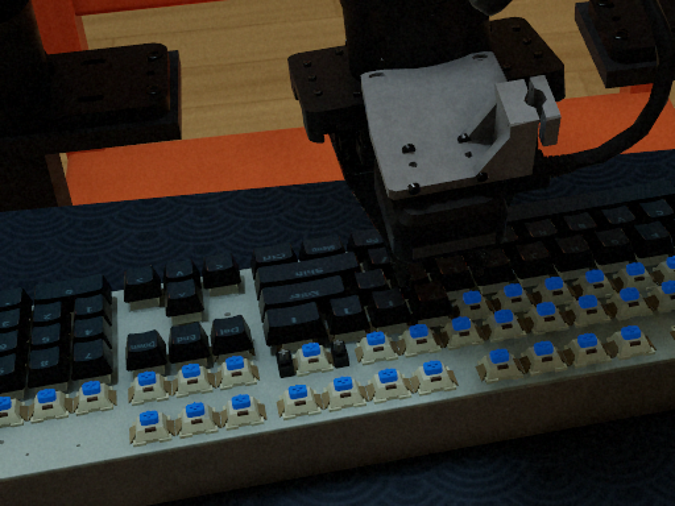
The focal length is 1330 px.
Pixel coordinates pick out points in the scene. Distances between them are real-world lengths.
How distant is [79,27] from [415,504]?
870mm

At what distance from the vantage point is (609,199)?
2.107 ft

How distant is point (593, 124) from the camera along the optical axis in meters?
1.348

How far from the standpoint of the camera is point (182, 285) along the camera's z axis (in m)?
0.614

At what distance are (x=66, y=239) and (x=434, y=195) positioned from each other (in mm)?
297

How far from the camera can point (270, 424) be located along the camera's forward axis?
541mm

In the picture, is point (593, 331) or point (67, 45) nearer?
point (593, 331)

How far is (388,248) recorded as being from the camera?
1.809 ft

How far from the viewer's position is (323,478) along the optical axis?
56.3 cm

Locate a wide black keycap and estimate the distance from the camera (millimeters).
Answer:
(278,324), 577 millimeters

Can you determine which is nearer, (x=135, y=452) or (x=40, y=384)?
(x=135, y=452)

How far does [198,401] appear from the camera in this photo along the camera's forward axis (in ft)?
1.837

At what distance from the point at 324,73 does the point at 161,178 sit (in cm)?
81.8

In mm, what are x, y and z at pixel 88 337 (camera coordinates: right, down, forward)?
(-110, 37, 585)

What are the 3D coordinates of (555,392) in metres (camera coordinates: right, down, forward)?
(0.091, 0.058, 0.554)

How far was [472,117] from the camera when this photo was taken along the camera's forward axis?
1.548 feet

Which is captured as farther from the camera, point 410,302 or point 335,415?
point 410,302

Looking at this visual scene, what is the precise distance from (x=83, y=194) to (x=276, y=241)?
676mm
